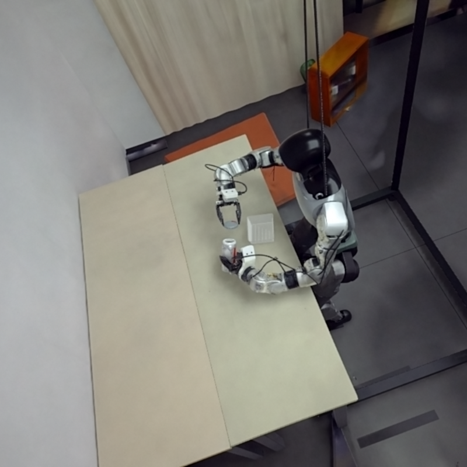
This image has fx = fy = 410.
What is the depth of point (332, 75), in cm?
250.6
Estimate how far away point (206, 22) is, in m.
2.514
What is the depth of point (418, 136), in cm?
263.4
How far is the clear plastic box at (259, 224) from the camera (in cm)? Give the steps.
True size ≈ 10.9 cm
Edges: (259, 214), (261, 243)
Size in the image = √((261 − 259)² + (243 − 214)²) = 29 px
Depth = focal length × true size ÷ size in the image = 410 × 10.9 ÷ 29 = 154.1 cm
